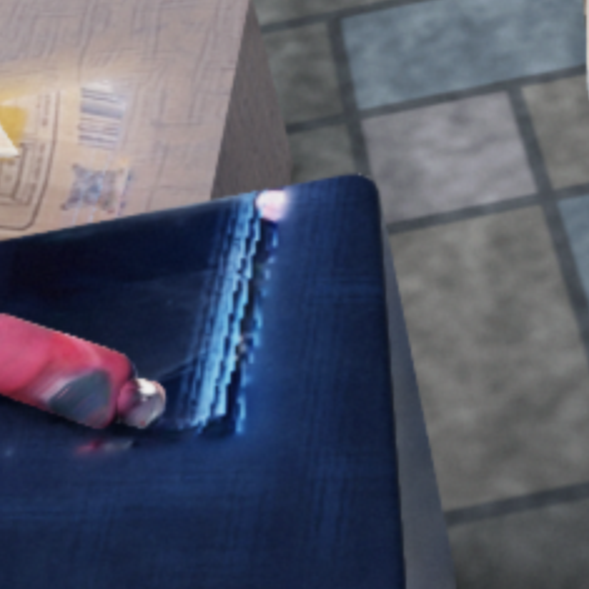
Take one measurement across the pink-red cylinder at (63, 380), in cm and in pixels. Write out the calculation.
True size: about 3.0 cm
Edge pixels: (52, 413), (78, 338)
Apparent size = sqrt((78 - 52)^2 + (413 - 338)^2) = 79 px
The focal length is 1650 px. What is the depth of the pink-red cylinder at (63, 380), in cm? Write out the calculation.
Distance from the camera = focal length * true size / apparent size = 1650 * 3.0 / 79 = 62.7 cm
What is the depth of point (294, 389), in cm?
63.2
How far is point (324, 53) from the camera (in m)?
1.25
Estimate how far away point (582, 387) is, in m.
1.01
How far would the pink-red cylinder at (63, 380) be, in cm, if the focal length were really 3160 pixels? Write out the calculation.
Distance from the camera = focal length * true size / apparent size = 3160 * 3.0 / 79 = 120.0 cm
